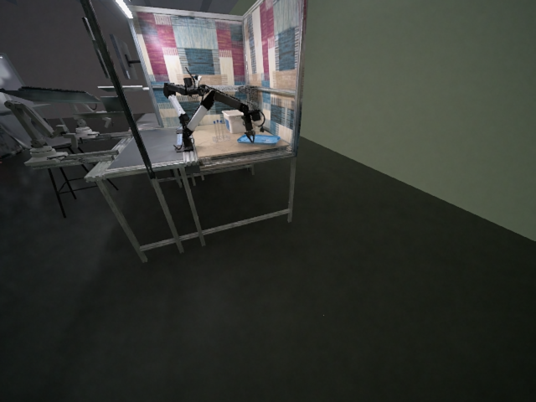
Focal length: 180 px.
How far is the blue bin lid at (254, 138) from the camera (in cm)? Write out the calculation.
True span ≈ 34.8 cm
Edge pixels: (238, 138), (278, 140)
Apparent span = sqrt((278 - 238)^2 + (140 - 138)^2) = 40 px
Depth = focal length * true span / apparent span = 180 * 34.8 / 40 = 156.6 cm
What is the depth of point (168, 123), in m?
2.095
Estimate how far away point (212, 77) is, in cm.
202.6
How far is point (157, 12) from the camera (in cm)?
162.2
